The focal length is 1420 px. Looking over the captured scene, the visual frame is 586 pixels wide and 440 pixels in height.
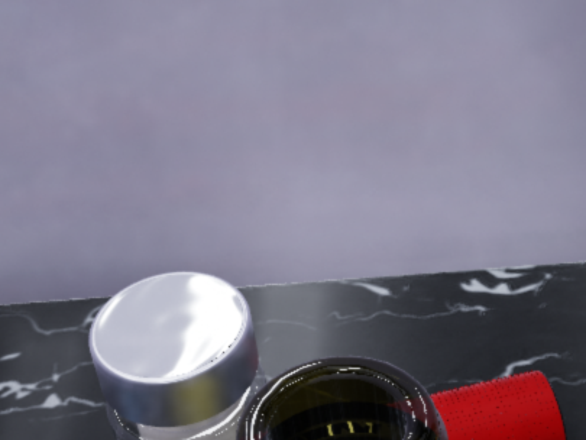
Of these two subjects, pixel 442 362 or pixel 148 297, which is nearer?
pixel 148 297

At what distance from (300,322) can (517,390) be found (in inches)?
5.22

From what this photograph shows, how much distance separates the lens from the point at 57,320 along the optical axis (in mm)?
661

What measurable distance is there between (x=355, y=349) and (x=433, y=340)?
0.034m

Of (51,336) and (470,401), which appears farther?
(51,336)

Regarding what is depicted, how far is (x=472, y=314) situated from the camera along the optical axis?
626mm

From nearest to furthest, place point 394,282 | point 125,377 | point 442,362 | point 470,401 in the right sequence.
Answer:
1. point 125,377
2. point 470,401
3. point 442,362
4. point 394,282

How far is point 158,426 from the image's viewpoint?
0.281 metres

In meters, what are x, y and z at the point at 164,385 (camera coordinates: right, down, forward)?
(-0.025, 0.032, 0.273)

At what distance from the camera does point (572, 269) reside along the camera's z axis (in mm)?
640

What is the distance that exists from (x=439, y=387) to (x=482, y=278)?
7.0 cm

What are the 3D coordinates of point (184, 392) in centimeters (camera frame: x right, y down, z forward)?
(-2.1, 3.4, 27.5)

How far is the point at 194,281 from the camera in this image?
11.60 inches

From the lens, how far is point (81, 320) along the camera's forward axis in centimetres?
65.9

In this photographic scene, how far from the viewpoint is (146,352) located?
11.01 inches

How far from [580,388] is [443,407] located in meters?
0.081

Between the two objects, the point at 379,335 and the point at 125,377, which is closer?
the point at 125,377

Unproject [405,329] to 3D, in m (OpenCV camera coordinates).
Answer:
(0.050, 0.048, 0.625)

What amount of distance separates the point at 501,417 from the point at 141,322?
0.268m

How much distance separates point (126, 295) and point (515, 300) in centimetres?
36.2

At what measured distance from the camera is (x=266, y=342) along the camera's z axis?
2.068ft

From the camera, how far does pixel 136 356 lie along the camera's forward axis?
0.279 metres

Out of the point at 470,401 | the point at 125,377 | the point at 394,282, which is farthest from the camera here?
the point at 394,282
